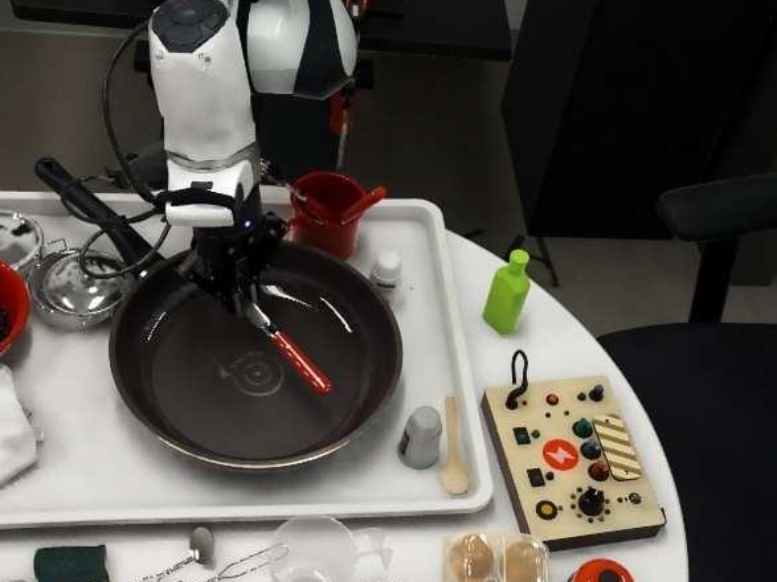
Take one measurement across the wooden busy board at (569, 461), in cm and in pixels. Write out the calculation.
True size: about 15.3 cm
Edges: (504, 482), (633, 442)
Size in pixels = sqrt((633 - 504)^2 + (482 - 442)^2) = 135 px
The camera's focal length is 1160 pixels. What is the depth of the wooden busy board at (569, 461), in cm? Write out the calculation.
Distance from the camera = focal length * true size / size in pixels = 1160 * 15.3 / 135 = 131.5 cm
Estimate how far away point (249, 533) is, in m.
1.163
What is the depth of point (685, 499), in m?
1.591
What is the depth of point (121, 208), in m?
1.398
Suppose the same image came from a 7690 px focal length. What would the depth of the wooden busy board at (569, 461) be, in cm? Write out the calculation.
Distance from the camera = focal length * true size / size in pixels = 7690 * 15.3 / 135 = 871.5 cm
